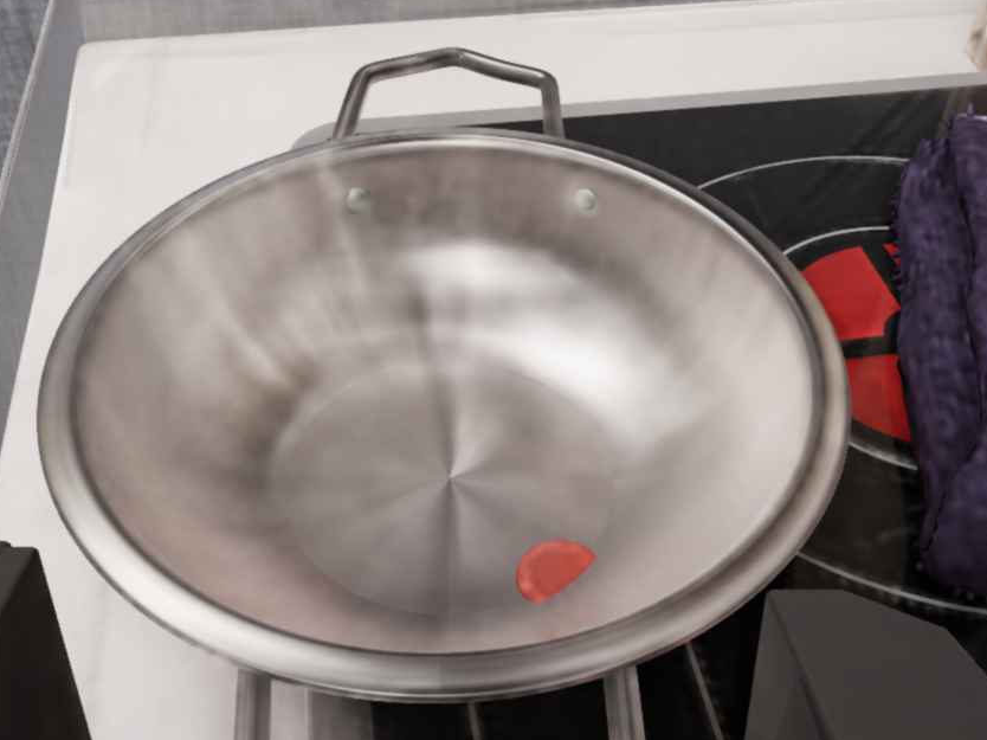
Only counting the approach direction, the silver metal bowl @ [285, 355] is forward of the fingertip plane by 8 centimetres.
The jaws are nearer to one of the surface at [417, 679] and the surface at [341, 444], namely the surface at [417, 679].
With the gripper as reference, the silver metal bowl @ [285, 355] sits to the left.
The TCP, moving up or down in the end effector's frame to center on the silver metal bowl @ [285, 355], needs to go 2 centimetres down.
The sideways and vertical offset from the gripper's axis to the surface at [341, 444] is 2 centimetres left and 3 centimetres down.
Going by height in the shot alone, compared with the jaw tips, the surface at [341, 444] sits higher.
